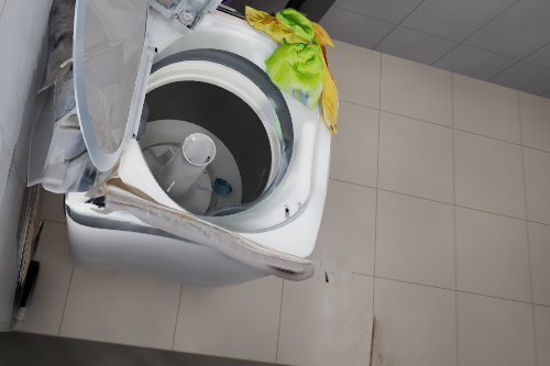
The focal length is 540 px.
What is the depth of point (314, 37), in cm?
151.5
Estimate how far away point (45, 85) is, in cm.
125.3
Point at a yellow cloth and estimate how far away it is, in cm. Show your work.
Position in the image: (266, 21)
Edge pixels: (245, 12), (299, 42)
Apparent size = sqrt((299 - 245)^2 + (42 - 12)^2) = 62 px
True size ≈ 17.3 cm
Distance from the camera = focal length * true size / apparent size = 540 * 17.3 / 62 = 150.7 cm
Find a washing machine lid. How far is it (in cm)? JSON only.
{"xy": [106, 76], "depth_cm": 97.4}
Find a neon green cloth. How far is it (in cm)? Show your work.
Position in the image: (306, 63)
Edge pixels: (273, 51), (323, 64)
Apparent size = sqrt((323 - 273)^2 + (64 - 51)^2) = 52 px
True size ≈ 14.4 cm
Distance from the camera = focal length * true size / apparent size = 540 * 14.4 / 52 = 149.5 cm
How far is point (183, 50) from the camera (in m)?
1.517
